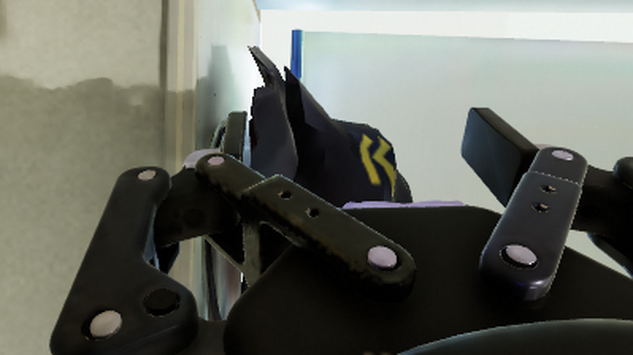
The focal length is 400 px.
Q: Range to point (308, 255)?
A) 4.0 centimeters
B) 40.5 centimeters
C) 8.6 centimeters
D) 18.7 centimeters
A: C
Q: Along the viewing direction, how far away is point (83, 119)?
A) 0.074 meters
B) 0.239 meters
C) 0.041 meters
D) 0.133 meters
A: B
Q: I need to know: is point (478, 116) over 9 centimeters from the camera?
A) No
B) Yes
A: B
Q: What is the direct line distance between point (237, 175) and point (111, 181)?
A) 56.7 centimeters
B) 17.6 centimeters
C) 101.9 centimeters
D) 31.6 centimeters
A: B
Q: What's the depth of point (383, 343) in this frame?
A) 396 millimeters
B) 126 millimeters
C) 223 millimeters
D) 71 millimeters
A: D
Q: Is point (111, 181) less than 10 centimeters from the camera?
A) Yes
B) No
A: B
